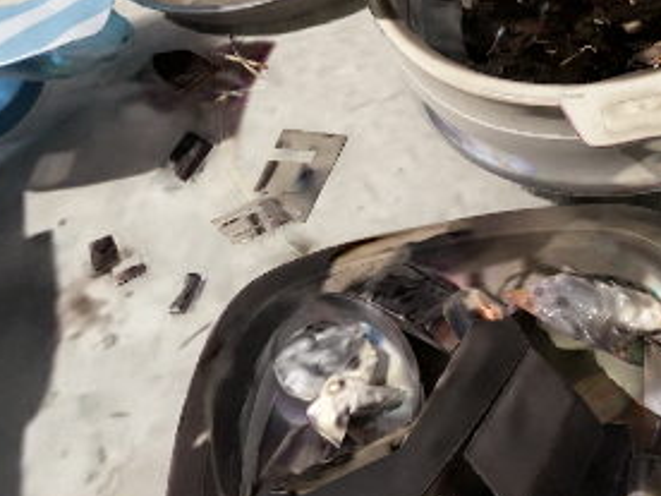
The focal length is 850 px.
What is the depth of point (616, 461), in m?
0.266
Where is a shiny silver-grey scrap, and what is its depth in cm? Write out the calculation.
Position in the image: (597, 317)
Endpoints: (587, 344), (618, 276)
Span in pixels = √((618 - 587)² + (344 - 276)²) = 75 px
Actual span ≈ 2.7 cm
Distance from the camera = focal length · actual span / span in pixels = 850 · 2.7 / 75 = 30.6 cm
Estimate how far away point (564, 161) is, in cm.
30.1
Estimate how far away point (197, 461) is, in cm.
28.4
